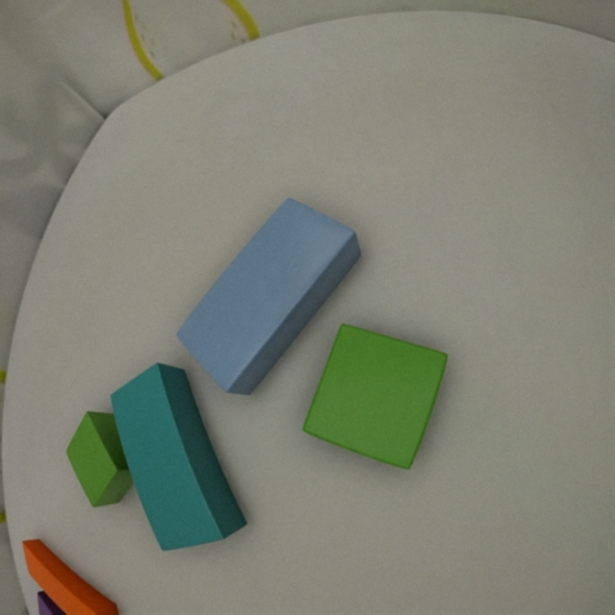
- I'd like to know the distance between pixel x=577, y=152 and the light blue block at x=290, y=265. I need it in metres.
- Approximately 0.135 m
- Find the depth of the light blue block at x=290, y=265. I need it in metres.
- Approximately 0.084 m
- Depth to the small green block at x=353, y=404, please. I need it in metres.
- Approximately 0.067 m
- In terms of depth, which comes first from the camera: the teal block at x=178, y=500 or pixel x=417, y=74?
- The teal block at x=178, y=500
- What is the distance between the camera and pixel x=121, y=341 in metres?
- Approximately 0.116 m
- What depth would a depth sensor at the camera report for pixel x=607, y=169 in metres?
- Approximately 0.075 m
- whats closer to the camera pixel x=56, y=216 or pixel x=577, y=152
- Pixel x=577, y=152
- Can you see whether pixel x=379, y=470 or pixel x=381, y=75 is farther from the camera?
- Pixel x=381, y=75
